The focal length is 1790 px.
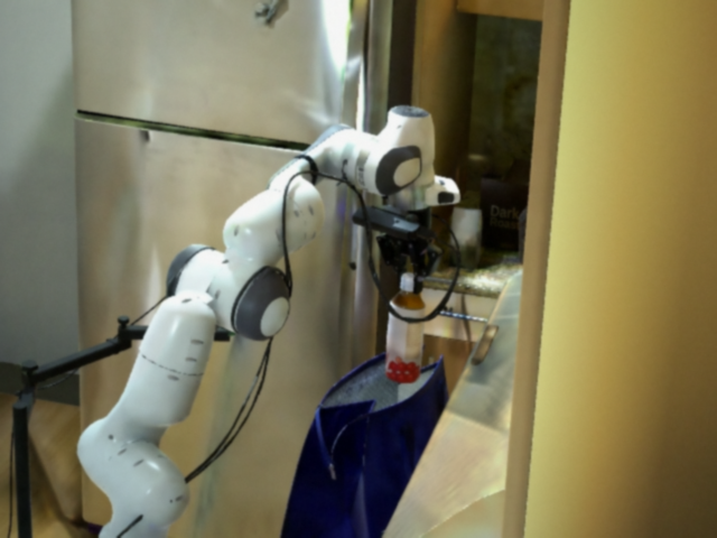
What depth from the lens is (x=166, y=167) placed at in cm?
422.0

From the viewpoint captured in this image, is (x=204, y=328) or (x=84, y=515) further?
(x=84, y=515)

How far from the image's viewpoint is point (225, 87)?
13.446ft

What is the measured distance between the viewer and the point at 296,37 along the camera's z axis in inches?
157.72

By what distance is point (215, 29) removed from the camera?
13.289 feet

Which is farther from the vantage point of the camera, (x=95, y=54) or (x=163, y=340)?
(x=95, y=54)

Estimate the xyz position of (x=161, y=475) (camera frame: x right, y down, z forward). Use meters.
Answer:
(-0.306, 0.321, 2.776)

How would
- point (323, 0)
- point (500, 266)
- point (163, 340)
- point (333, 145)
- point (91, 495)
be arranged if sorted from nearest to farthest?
point (163, 340)
point (333, 145)
point (323, 0)
point (500, 266)
point (91, 495)

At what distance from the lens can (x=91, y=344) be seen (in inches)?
176.23

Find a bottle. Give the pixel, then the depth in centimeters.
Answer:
[402, 367], 331.2 centimeters

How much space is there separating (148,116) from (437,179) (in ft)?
3.869

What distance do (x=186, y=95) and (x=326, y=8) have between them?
41.0cm

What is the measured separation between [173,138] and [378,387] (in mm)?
986

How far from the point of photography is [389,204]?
10.465ft

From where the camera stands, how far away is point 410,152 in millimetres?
3078

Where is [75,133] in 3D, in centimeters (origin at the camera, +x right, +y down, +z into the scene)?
(-67.6, -32.3, 427.0)

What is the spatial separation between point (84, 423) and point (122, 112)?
0.862m

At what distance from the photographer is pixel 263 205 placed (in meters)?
2.867
